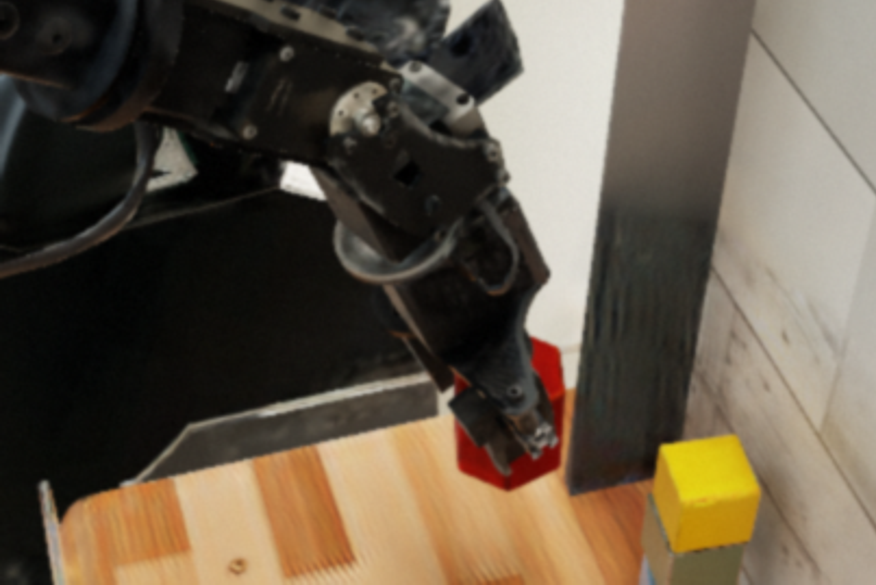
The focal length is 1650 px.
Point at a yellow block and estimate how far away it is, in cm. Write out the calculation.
Position in the image: (709, 470)
Endpoints: (698, 439), (714, 545)
Apparent span = sqrt((714 - 698)^2 + (545 - 439)^2) = 107 px
Real span: about 3.8 cm
Distance from the camera = focal length * real span / apparent span = 1650 * 3.8 / 107 = 58.6 cm
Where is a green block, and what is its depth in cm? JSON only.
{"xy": [668, 562], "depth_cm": 59.5}
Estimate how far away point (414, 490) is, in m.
0.682
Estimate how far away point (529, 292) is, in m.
0.526
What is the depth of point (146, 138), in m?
0.417
